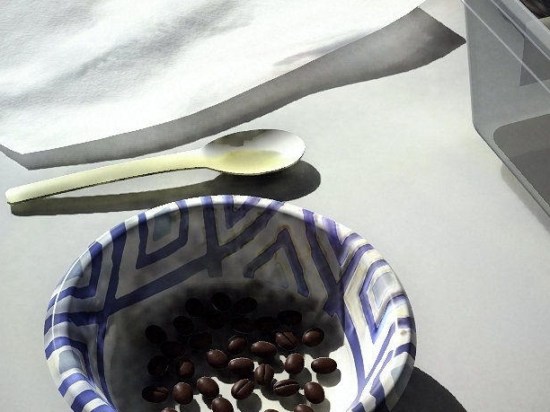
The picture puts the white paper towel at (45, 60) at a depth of 723 mm.
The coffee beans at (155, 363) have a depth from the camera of 551 mm.
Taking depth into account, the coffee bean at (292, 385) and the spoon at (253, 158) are 156 mm apart.
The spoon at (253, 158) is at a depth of 664 mm.
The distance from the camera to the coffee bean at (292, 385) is 544 mm.
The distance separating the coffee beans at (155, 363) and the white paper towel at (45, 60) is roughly 240 mm.
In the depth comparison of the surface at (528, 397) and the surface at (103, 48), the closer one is the surface at (528, 397).
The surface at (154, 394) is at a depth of 538 mm.
